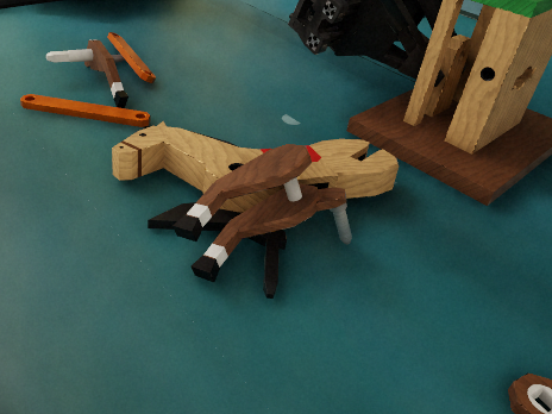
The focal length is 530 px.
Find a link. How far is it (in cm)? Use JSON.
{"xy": [124, 113], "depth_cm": 40.8}
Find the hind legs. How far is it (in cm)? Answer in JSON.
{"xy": [276, 174], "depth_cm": 27.7}
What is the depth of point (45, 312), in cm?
26.0
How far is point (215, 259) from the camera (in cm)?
27.9
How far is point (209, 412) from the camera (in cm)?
22.4
